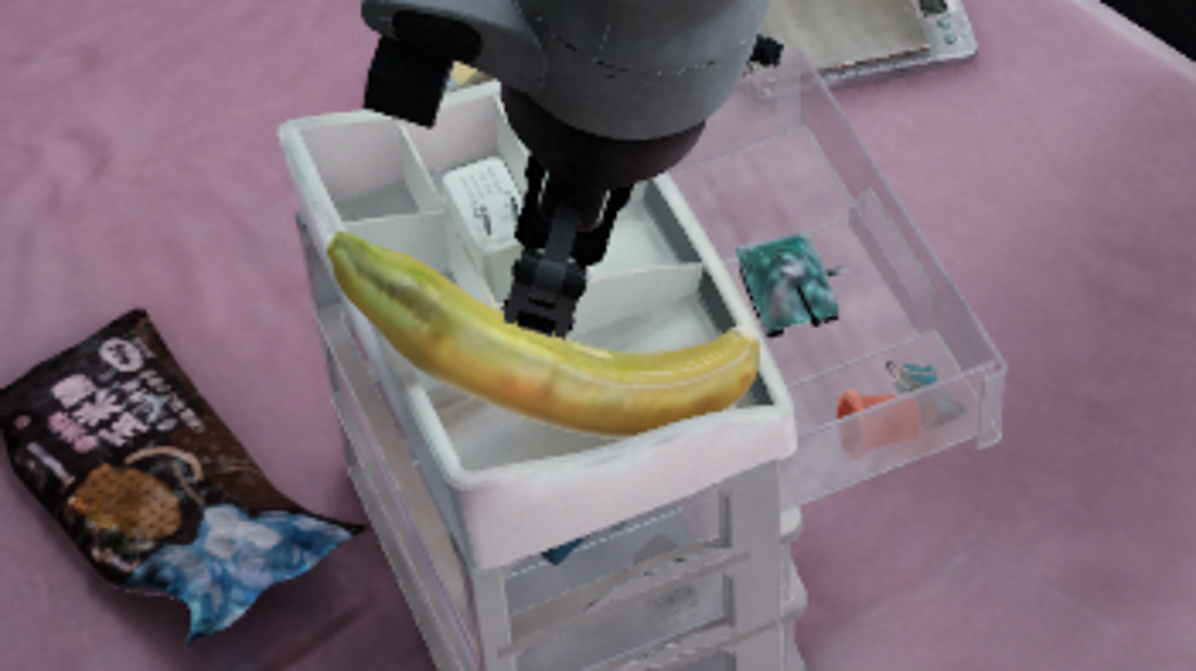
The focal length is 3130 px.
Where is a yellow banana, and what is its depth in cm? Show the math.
Position in the image: (506, 359)
Opposite edges: (358, 308), (739, 399)
Apparent size = √((739 - 358)² + (399 - 308)²) = 392 px
True size ≈ 16.0 cm
Distance = focal length × true size / apparent size = 3130 × 16.0 / 392 = 127.8 cm
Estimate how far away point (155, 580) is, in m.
1.446
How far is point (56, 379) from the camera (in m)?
1.540
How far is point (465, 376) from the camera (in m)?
1.247
